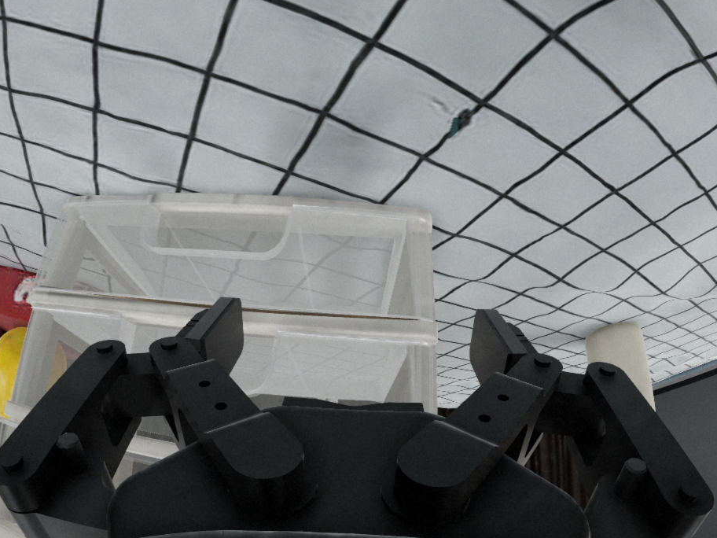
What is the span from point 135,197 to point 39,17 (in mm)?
111

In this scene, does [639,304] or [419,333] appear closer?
[419,333]

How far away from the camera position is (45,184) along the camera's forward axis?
192mm

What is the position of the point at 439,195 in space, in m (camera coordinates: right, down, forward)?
(0.039, -0.035, 0.194)

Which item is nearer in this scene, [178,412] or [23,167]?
[178,412]

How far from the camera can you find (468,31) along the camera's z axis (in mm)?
117

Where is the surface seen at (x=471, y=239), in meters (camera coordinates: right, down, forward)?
(0.064, -0.017, 0.227)

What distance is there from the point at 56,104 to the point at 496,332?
20.3 centimetres

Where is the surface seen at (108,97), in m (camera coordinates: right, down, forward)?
(-0.107, -0.072, 0.142)

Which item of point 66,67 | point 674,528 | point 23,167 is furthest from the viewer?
point 23,167

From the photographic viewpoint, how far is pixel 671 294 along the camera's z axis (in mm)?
267

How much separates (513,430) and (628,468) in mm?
26

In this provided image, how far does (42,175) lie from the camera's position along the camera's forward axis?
0.604 ft

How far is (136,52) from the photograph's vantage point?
12.3cm

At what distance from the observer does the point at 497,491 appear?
61mm

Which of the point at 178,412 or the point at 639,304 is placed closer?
the point at 178,412

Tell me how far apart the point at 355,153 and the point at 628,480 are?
0.154 metres

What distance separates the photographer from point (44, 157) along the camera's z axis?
0.172 m

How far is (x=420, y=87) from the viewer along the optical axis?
0.139 metres

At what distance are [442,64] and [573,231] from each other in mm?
136

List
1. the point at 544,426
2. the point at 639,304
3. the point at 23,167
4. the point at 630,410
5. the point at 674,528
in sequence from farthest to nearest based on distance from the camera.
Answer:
1. the point at 639,304
2. the point at 23,167
3. the point at 544,426
4. the point at 630,410
5. the point at 674,528

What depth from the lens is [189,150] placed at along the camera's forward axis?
17.2 centimetres

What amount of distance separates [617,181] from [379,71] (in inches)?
5.12
